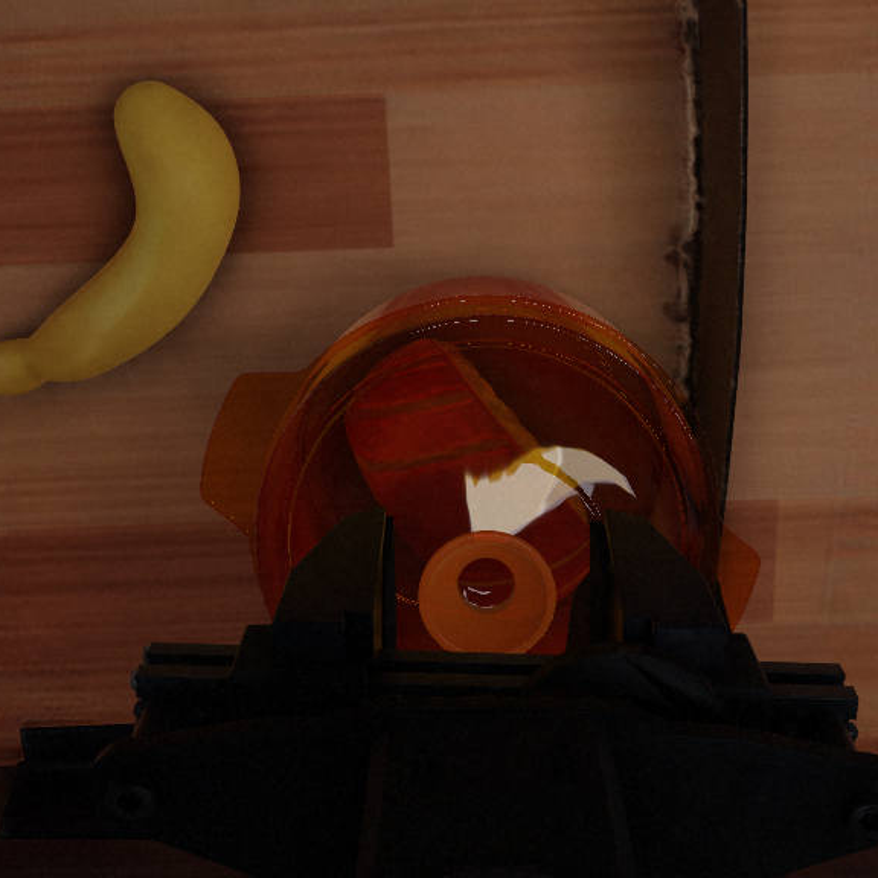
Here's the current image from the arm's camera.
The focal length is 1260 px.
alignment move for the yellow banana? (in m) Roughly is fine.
Approximately 0.07 meters left and 0.04 meters up.
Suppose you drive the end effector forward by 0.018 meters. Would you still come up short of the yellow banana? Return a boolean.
True
